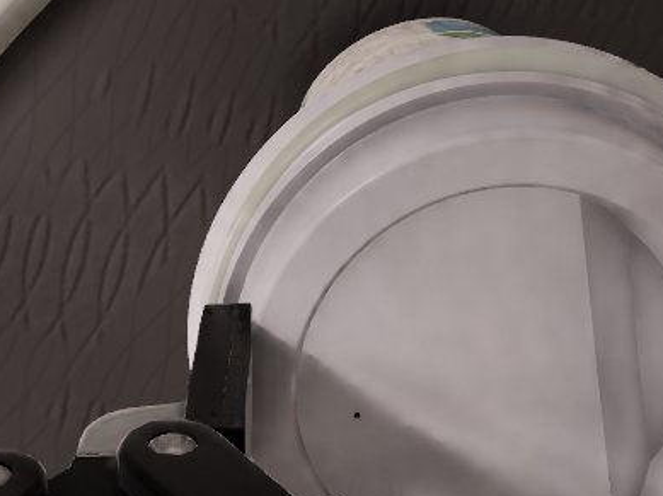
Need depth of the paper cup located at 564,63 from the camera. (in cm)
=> The paper cup located at 564,63 sits about 15.2 cm away.
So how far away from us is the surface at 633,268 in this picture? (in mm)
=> Looks like 160 mm.
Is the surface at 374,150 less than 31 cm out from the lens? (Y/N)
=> Y
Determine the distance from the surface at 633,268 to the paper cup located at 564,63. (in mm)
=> About 31 mm.
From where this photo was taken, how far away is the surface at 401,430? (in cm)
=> I'd estimate 16.1 cm.
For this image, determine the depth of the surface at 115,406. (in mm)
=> Somewhere near 302 mm.
